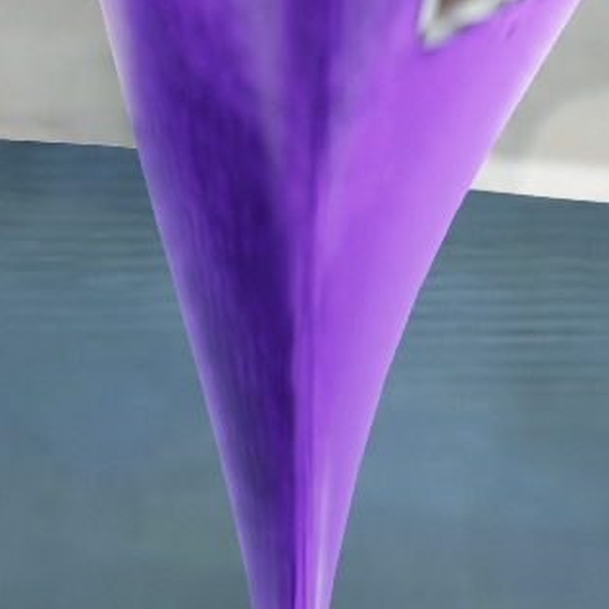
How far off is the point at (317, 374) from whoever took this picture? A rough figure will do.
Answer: The depth is 8 cm.
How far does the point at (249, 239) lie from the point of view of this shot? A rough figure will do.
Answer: Its depth is about 8 cm.
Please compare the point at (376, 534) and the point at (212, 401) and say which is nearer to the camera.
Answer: The point at (212, 401) is nearer.
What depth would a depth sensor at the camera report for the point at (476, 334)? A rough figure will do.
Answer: 41 cm.
